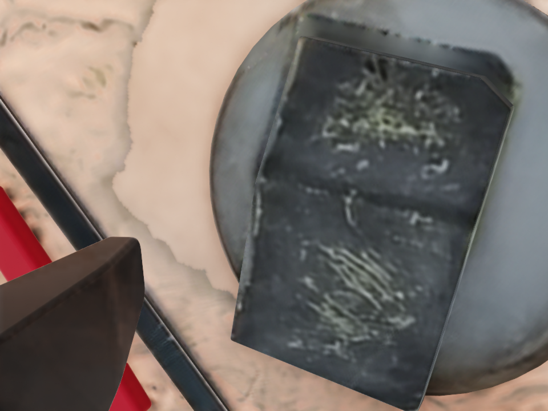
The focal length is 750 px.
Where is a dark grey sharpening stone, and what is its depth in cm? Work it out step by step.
Location: (400, 246)
Edges: (313, 373), (411, 58)
Apparent size = sqrt((411 - 313)^2 + (373 - 58)^2) = 330 px
True size ≈ 10.7 cm
Distance from the camera = focal length * true size / apparent size = 750 * 10.7 / 330 = 24.3 cm
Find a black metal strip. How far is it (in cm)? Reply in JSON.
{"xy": [51, 195], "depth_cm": 27.6}
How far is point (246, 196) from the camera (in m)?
0.249
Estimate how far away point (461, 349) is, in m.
0.245
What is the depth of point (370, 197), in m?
0.227
